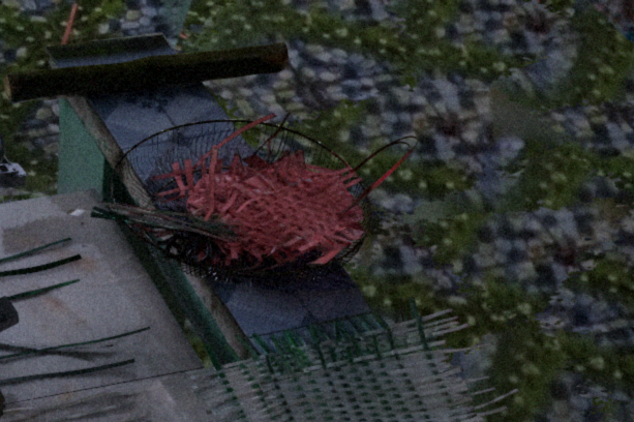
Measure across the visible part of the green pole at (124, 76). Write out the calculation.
True size ≈ 55.9 cm
Edges: (5, 90), (288, 57)
Apparent size = sqrt((288 - 5)^2 + (90 - 57)^2) = 285 px
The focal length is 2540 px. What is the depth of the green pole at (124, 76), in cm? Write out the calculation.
Depth = focal length * true size / apparent size = 2540 * 55.9 / 285 = 498.2 cm
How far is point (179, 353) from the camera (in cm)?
447.2
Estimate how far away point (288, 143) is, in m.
6.105
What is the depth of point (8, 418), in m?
4.294
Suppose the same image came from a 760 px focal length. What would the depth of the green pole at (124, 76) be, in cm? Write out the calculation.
Depth = focal length * true size / apparent size = 760 * 55.9 / 285 = 149.1 cm
